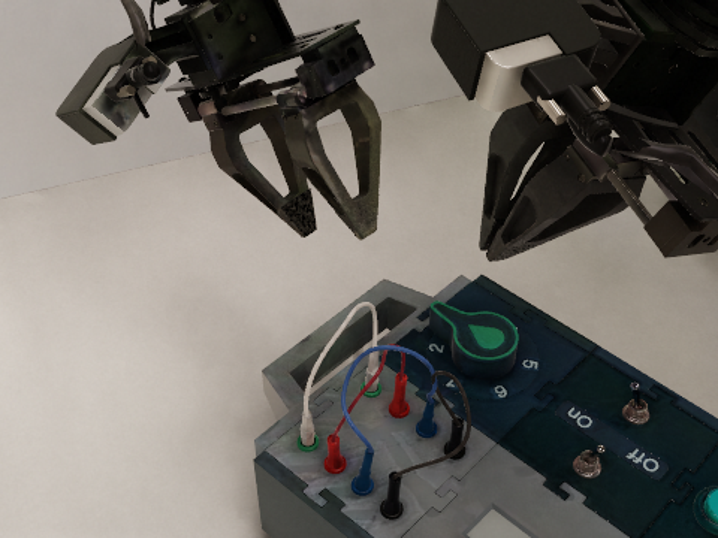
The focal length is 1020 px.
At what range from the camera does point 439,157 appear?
95.6 centimetres

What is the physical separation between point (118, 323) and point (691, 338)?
17.61 inches

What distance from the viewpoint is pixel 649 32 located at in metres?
0.387

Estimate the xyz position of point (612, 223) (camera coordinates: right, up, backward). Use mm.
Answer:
(222, 40, -890)

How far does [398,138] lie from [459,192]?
0.096 meters

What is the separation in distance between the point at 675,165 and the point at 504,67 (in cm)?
6.7

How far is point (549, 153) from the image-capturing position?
1.615 ft

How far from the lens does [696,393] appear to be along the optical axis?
75.3cm

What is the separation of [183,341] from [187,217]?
14.5 cm

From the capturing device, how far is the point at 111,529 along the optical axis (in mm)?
674

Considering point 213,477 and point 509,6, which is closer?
point 509,6

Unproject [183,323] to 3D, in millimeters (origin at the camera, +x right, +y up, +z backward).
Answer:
(-137, -43, -805)

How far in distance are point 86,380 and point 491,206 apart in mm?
395

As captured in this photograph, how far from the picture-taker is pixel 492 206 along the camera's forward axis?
0.494m

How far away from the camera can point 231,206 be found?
905mm

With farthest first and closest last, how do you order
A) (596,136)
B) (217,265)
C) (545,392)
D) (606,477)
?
(217,265), (545,392), (606,477), (596,136)

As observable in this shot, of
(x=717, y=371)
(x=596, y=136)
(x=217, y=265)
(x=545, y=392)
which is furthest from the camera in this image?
(x=217, y=265)

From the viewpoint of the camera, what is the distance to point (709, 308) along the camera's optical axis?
2.676ft

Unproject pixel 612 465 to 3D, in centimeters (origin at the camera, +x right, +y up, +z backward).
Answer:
(15.3, -11.8, -61.2)

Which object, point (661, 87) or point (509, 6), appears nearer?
point (509, 6)

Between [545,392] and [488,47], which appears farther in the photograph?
[545,392]

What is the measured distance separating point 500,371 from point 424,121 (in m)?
0.400

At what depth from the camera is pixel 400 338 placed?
0.686 meters
